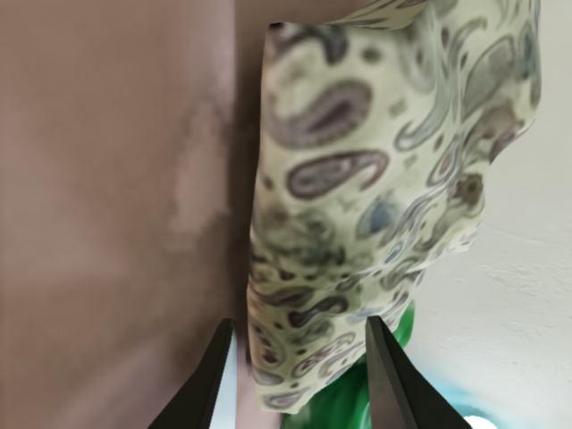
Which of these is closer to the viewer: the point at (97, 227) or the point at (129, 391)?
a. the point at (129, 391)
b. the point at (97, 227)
b
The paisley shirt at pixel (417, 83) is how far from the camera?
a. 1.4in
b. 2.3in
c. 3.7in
c
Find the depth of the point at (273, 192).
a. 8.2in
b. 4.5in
b
